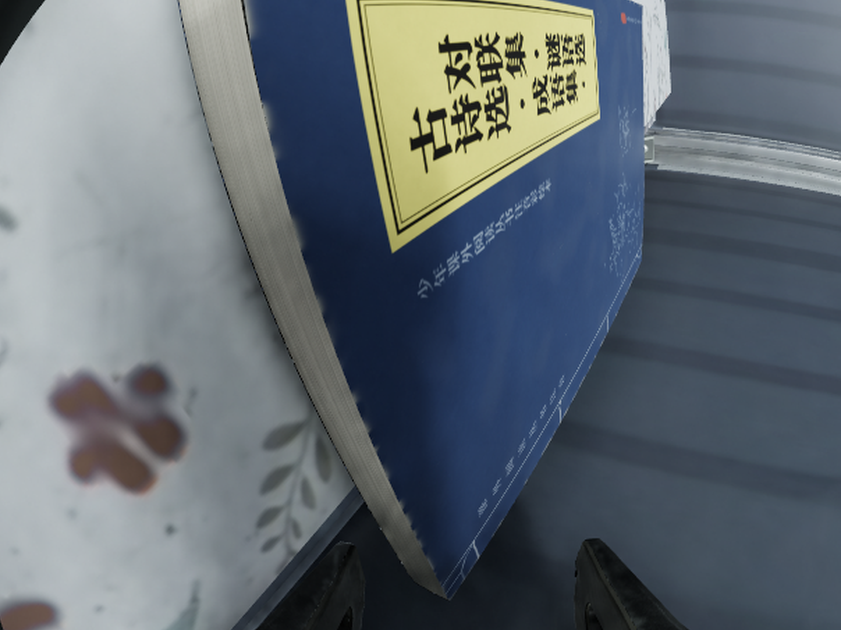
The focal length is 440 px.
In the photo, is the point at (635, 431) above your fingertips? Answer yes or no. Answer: yes
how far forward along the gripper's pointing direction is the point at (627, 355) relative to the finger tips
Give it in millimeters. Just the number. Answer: 110
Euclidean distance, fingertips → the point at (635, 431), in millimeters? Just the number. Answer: 95
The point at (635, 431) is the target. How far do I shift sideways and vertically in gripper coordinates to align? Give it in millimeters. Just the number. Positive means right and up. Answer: (+65, -15)
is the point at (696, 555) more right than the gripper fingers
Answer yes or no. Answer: yes
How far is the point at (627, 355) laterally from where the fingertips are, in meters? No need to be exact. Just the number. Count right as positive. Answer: +0.07
